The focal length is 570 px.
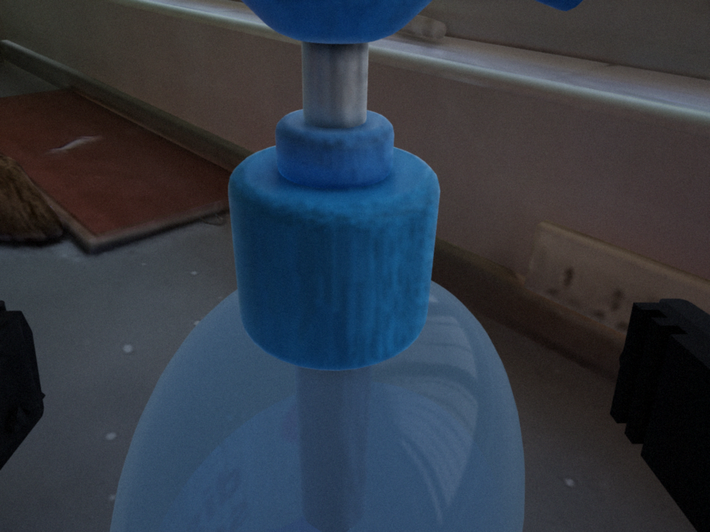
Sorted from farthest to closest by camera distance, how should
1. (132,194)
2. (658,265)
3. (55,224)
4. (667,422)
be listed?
(132,194) → (55,224) → (658,265) → (667,422)

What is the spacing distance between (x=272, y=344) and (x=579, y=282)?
34.8cm

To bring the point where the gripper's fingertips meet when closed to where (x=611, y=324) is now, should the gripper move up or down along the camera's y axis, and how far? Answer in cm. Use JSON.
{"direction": "down", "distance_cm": 2.8}

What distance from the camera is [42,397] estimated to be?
6.9 cm

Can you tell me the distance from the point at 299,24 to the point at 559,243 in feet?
1.18

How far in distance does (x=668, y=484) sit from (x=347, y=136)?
5.9 centimetres

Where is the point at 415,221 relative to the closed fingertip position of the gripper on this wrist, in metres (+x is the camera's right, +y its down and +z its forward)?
(0.011, -0.018, 0.015)

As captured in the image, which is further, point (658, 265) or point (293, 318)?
point (658, 265)

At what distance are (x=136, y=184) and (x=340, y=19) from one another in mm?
627

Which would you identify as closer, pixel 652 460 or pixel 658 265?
pixel 652 460

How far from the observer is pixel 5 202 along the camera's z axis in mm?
589

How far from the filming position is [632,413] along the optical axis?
0.225ft

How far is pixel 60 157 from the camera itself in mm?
717

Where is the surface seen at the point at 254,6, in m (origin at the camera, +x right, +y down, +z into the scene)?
(-0.013, -0.034, 0.075)

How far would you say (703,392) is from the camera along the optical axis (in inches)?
2.18

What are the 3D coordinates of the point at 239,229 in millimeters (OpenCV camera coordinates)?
(-18, -6, 89)

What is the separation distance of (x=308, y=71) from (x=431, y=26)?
0.47 m

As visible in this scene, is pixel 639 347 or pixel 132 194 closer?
pixel 639 347

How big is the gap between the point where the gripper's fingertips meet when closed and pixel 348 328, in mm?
19

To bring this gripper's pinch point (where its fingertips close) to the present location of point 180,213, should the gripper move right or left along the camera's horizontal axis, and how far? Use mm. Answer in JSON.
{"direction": "left", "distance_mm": 178}

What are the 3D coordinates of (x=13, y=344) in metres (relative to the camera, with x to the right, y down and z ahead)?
(-0.038, 0.009, 0.064)

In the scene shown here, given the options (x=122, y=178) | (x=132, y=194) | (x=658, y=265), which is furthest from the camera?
(x=122, y=178)

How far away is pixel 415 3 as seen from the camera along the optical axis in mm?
73

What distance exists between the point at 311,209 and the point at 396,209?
12mm

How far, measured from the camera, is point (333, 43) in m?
0.08

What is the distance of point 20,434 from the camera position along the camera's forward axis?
0.216 feet

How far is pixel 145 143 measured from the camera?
768mm
